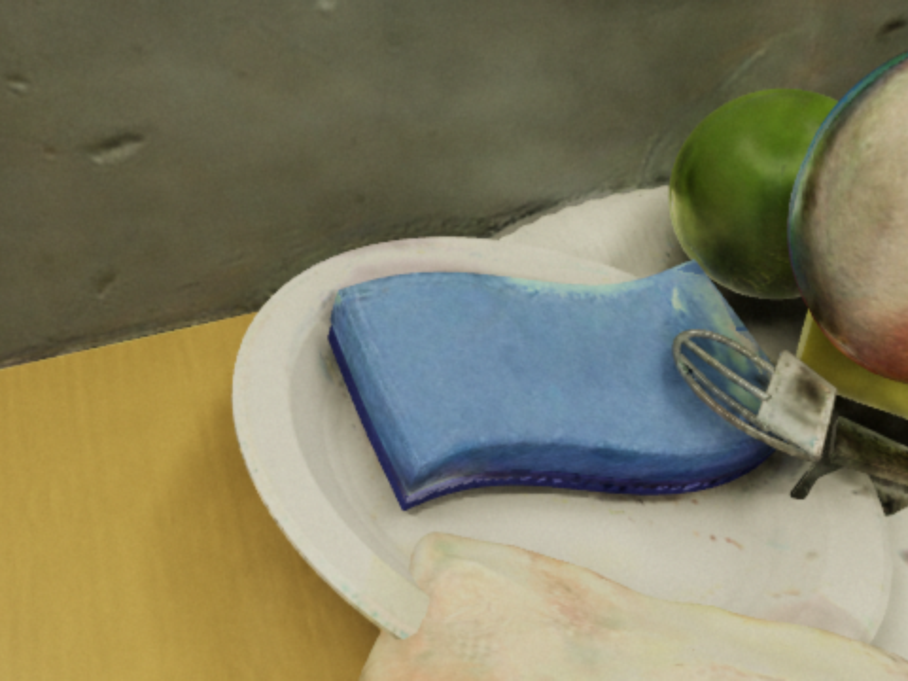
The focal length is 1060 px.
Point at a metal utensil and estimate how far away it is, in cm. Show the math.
Position in the image: (795, 417)
Opposite edges: (673, 341), (905, 506)
Span in the image = sqrt((905 - 673)^2 + (506 - 341)^2) = 285 px
Actual span ≈ 7.9 cm
Depth = focal length * actual span / span in the image = 1060 * 7.9 / 285 = 29.4 cm
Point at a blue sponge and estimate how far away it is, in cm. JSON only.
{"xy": [528, 364], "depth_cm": 28.1}
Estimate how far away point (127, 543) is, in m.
0.300
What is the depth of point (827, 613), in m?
0.250
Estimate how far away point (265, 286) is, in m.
0.368
